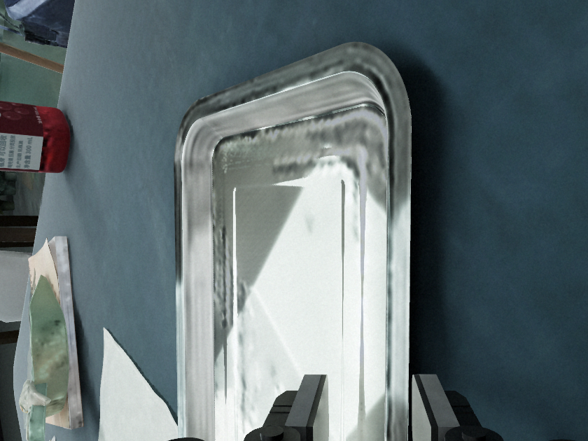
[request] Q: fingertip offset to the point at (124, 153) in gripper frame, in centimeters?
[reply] 20.1cm left, then 9.6cm up, then 27.8cm forward
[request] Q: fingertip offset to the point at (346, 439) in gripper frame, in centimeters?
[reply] 0.9cm left, then 4.2cm down, then 6.7cm forward
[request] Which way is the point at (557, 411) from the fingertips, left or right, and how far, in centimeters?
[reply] 5.5cm right
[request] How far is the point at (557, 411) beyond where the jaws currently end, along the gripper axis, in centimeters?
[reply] approx. 0.6cm
